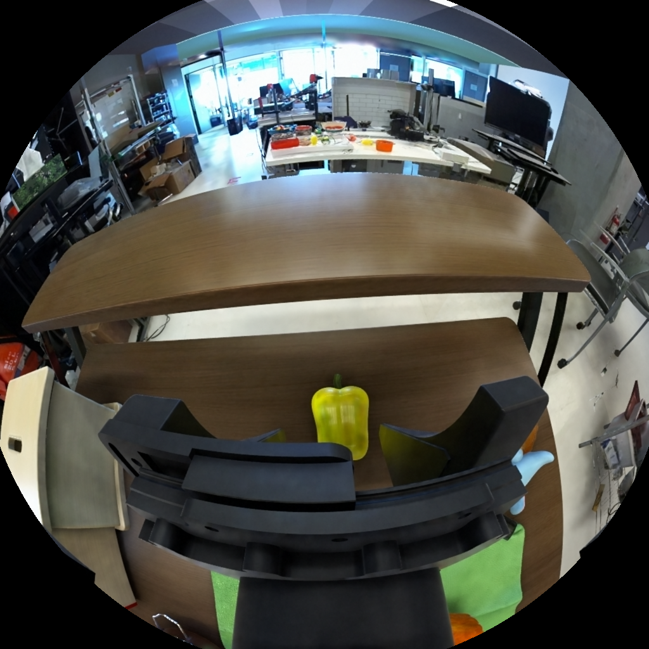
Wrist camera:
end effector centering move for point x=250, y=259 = 0.046m left, 0.109m up
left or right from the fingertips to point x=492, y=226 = right
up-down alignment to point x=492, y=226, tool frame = 0.138m up
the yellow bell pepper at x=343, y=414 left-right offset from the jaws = 0.008m right
